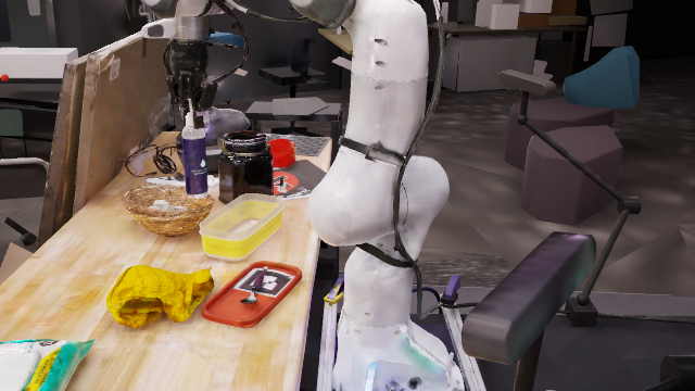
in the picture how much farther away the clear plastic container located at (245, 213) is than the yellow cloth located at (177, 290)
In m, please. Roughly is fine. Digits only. 0.4
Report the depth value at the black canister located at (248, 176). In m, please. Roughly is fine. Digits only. 1.7
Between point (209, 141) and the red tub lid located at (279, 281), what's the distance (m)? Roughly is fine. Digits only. 0.9
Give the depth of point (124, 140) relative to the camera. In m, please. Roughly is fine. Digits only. 2.0
